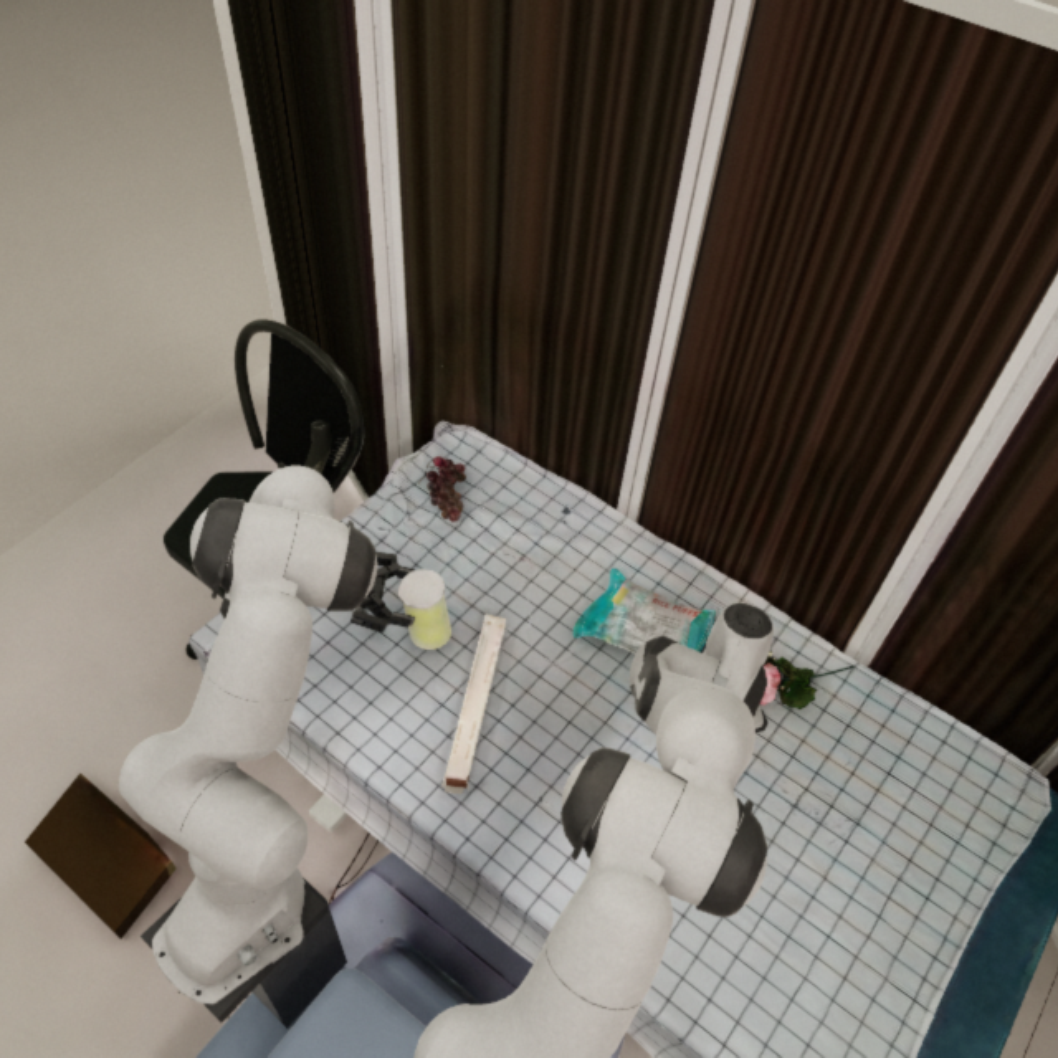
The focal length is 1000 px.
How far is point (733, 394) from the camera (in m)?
1.739
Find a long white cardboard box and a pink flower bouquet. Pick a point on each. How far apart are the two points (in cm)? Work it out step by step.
Long white cardboard box: pixel (471, 708), depth ~ 170.6 cm
Pink flower bouquet: pixel (797, 700), depth ~ 173.9 cm
Gap in the image plane ~ 56.1 cm
Depth gap = 173.9 - 170.6 = 3.3 cm
Distance = sqrt(gap in the image plane**2 + depth gap**2) = sqrt(56.1**2 + 3.3**2) = 56.2 cm
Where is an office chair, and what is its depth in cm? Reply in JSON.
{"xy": [308, 405], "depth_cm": 214.8}
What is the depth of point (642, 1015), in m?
1.477
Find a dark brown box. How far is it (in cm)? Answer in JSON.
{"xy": [66, 845], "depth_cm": 216.5}
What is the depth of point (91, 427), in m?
2.993
